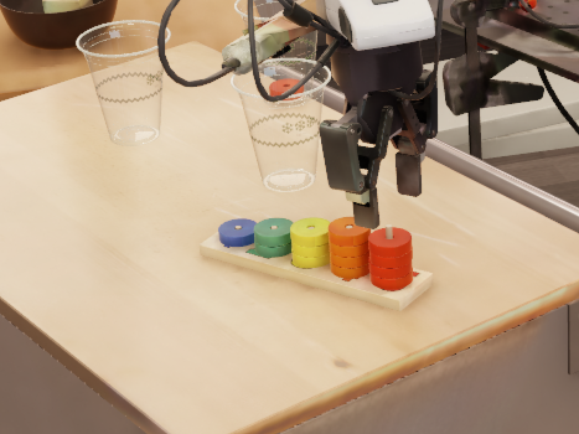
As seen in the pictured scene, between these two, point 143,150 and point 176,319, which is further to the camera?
point 143,150

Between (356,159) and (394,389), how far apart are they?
0.624ft

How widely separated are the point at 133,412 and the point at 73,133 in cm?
53.8

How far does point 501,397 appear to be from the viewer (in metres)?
1.616

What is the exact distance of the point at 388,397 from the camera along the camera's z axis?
1.536m

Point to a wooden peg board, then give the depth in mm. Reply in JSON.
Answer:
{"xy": [398, 299], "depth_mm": 1593}

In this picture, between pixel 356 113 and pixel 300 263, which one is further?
pixel 300 263

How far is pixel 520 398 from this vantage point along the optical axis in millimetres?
1630

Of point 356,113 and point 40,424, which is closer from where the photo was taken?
point 356,113

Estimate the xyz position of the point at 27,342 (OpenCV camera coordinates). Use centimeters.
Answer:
(-22.5, 10.8, 164.7)

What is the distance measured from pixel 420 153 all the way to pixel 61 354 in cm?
34.4

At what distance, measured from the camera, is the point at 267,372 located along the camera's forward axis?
152.6cm

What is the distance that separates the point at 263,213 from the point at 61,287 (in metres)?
0.212

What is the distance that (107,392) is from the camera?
5.026ft

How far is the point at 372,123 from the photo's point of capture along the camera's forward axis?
152.9cm

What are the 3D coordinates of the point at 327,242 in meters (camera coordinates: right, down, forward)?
(0.033, 0.022, 1.648)

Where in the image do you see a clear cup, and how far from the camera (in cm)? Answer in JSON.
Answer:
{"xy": [125, 102], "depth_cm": 190.1}

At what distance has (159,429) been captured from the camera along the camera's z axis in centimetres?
146.8

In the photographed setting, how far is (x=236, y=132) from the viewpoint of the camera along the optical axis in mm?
1946
